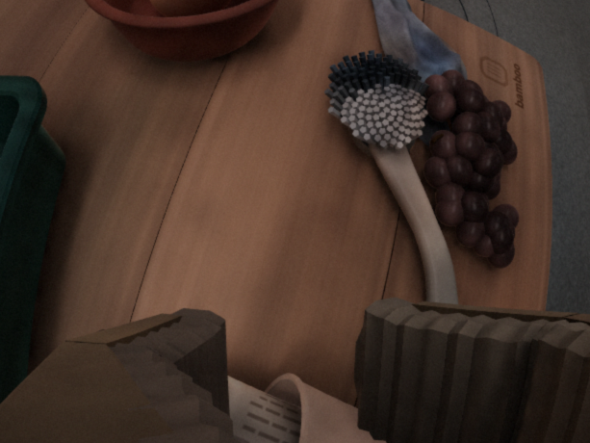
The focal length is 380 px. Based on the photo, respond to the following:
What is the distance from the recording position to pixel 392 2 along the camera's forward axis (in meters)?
0.303

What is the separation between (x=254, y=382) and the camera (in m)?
0.214

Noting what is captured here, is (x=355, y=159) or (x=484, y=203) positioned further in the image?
(x=355, y=159)

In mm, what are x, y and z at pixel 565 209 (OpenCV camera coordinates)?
(723, -35, 830)

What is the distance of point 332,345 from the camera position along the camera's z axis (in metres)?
0.226

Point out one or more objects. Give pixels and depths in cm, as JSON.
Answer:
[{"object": "white brush", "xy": [367, 95], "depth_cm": 23.0}, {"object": "dark purple grapes", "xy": [478, 159], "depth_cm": 23.8}]

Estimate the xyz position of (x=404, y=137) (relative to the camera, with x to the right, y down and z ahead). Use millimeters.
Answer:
(70, -54, 231)

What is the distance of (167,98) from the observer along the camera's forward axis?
0.832 feet

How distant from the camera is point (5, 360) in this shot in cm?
16.5

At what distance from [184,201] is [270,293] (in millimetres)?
81

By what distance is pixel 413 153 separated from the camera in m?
0.269

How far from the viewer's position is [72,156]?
0.764 ft

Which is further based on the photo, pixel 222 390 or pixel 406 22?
pixel 406 22

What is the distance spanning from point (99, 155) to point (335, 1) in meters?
0.241

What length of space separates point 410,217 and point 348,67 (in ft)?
0.356

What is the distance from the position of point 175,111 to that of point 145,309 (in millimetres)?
138

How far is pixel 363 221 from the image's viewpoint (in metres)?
0.250

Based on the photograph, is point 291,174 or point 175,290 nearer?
point 175,290
